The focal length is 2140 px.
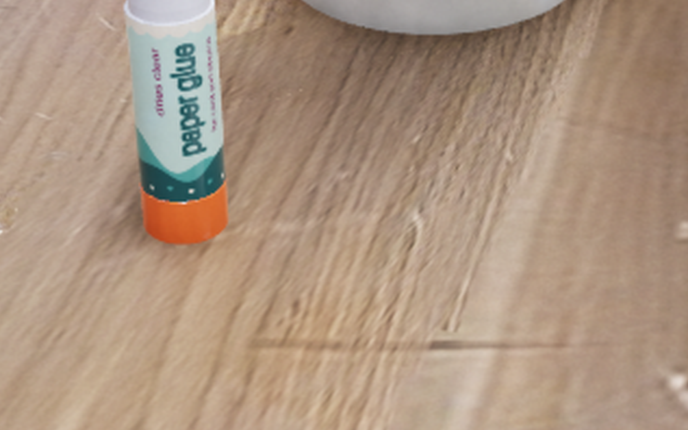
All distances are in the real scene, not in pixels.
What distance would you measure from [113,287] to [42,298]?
22 millimetres

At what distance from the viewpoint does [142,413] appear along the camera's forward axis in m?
0.593

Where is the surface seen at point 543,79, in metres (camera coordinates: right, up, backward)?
(0.069, 0.047, -0.743)

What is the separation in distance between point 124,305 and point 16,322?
0.032m

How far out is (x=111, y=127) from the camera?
0.724m

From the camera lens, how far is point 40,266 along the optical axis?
0.655 metres

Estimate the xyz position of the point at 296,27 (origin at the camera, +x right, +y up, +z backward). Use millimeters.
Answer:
(-17, 68, -780)

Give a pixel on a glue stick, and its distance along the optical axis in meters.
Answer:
(161, 53), 0.625 meters

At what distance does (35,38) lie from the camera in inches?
30.66

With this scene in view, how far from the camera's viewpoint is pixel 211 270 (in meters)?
0.651

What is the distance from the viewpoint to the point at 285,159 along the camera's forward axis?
2.307 ft

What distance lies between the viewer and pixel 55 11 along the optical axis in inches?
31.33

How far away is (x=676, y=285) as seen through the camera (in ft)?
2.092

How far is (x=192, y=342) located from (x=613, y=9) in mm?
244
